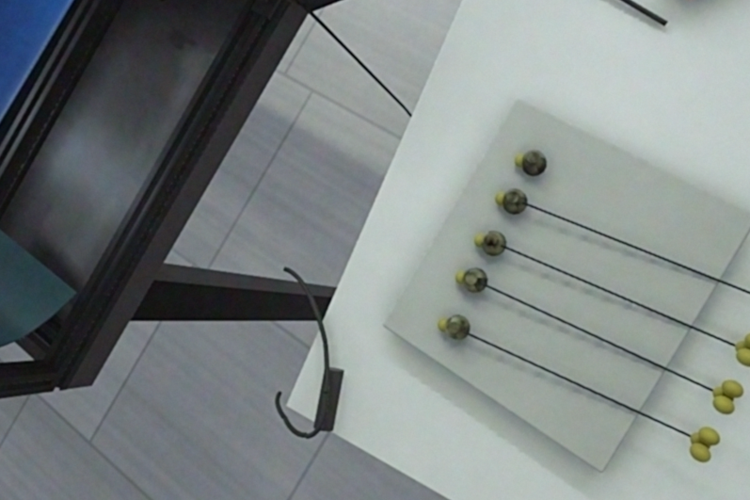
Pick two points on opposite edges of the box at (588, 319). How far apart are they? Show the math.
Physical size ≈ 19.0 cm
Edge pixels: (527, 423), (675, 174)
Size in pixels = √((675 - 527)² + (423 - 174)²) = 290 px
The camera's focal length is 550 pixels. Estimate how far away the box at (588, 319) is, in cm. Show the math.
Depth = focal length × physical size / size in pixels = 550 × 19.0 / 290 = 36.0 cm
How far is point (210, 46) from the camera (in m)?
0.479
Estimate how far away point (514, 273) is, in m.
0.377
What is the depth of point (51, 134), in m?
0.512
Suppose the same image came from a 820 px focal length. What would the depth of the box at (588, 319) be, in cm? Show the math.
Depth = focal length × physical size / size in pixels = 820 × 19.0 / 290 = 53.7 cm
